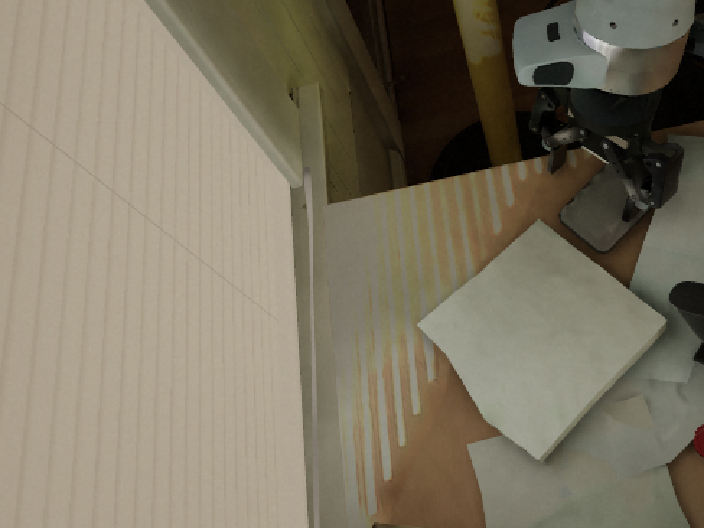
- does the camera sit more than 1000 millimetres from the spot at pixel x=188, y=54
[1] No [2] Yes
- [1]
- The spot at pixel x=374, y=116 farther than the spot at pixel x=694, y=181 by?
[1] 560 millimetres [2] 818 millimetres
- [2]
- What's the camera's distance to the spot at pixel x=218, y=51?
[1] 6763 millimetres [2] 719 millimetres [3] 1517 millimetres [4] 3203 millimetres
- [2]
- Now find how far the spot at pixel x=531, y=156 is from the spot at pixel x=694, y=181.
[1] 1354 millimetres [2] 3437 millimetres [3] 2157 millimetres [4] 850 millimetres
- [4]
